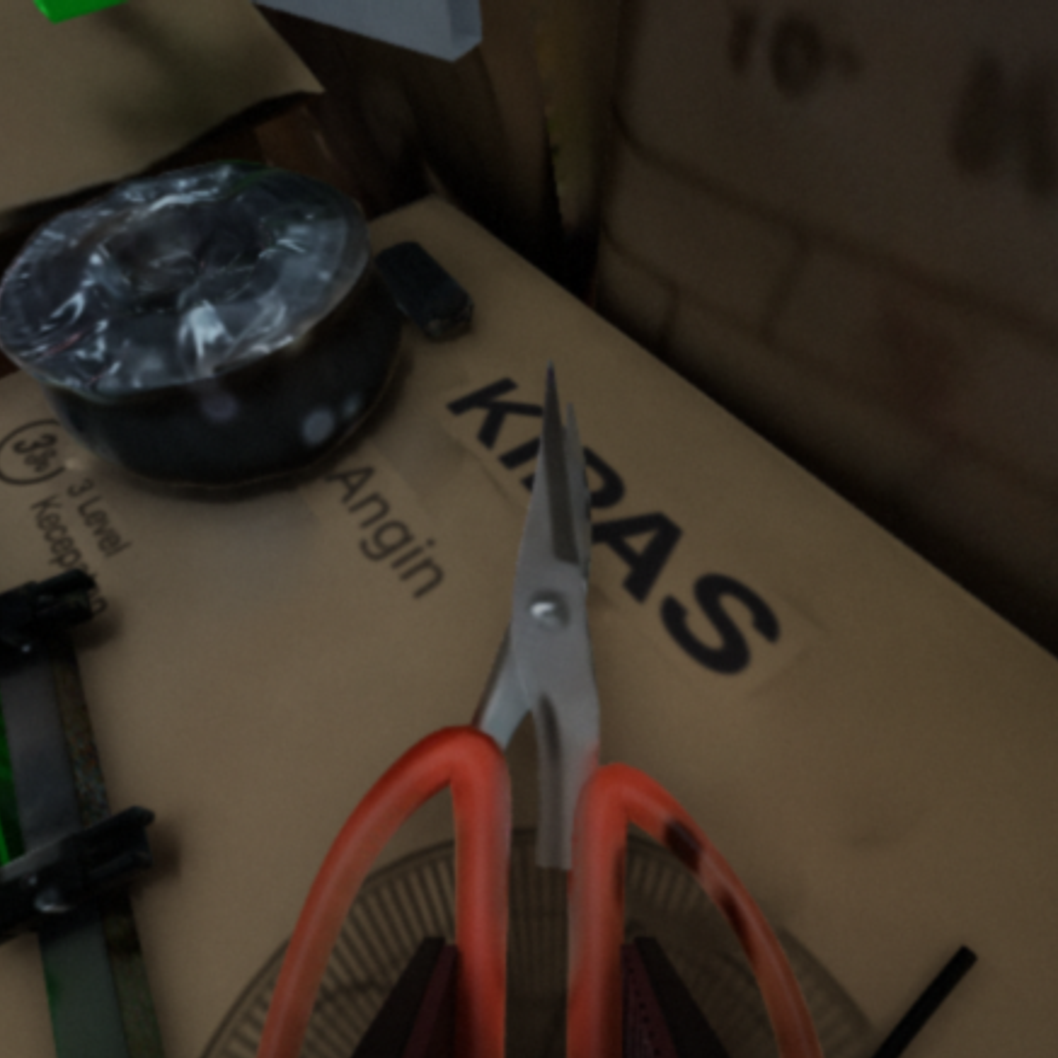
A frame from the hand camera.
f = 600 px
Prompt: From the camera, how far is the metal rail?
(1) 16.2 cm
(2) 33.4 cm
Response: (1)

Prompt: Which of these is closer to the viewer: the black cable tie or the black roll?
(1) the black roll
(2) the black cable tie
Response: (2)

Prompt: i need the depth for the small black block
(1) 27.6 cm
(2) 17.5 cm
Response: (1)

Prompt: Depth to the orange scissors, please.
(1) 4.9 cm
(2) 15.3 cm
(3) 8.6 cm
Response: (2)

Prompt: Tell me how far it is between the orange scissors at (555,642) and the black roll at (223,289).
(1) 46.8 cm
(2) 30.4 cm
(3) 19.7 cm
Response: (3)

